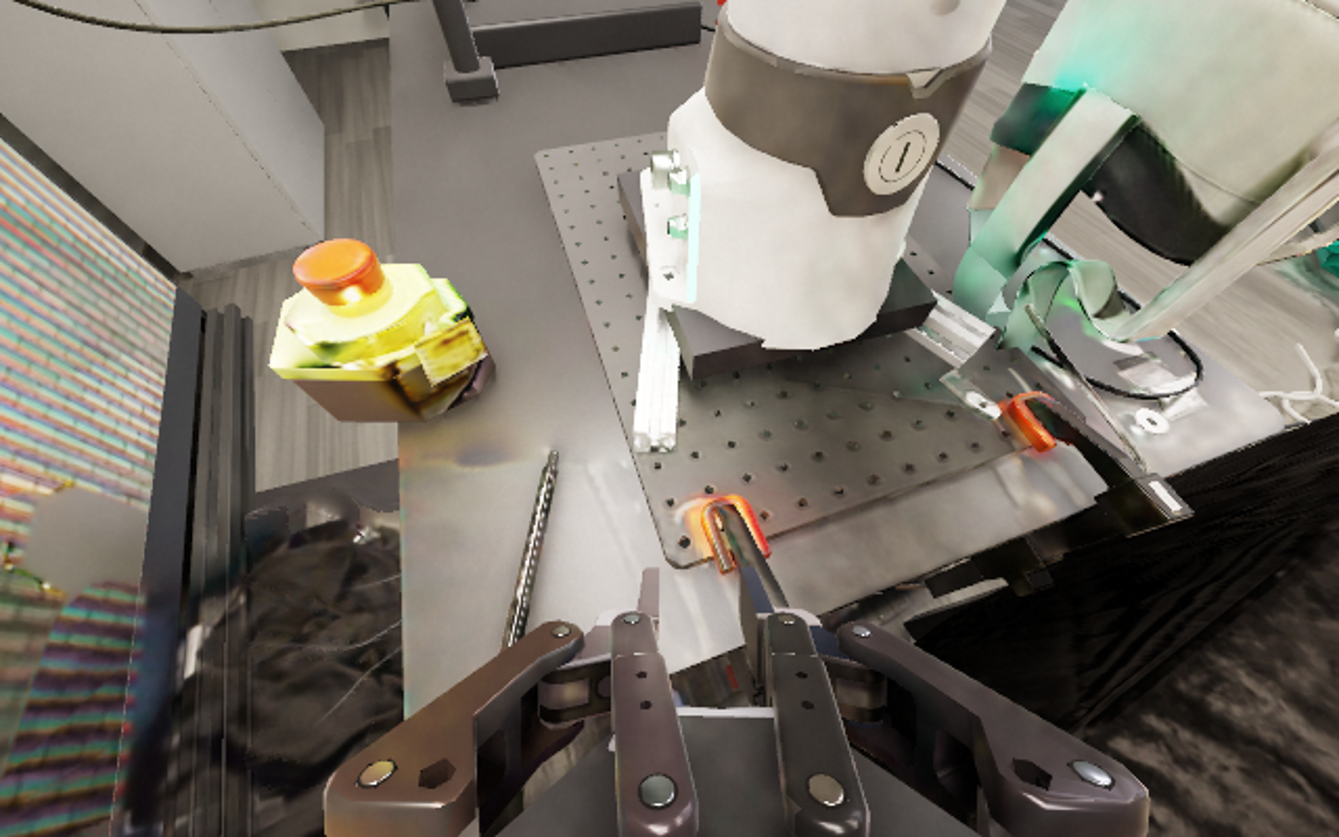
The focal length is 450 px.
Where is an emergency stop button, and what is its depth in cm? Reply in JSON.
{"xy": [337, 340], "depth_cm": 25.0}
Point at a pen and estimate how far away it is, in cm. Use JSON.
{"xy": [540, 513], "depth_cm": 26.8}
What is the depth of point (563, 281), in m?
0.395
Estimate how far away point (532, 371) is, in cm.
34.0
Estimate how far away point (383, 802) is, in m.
0.069
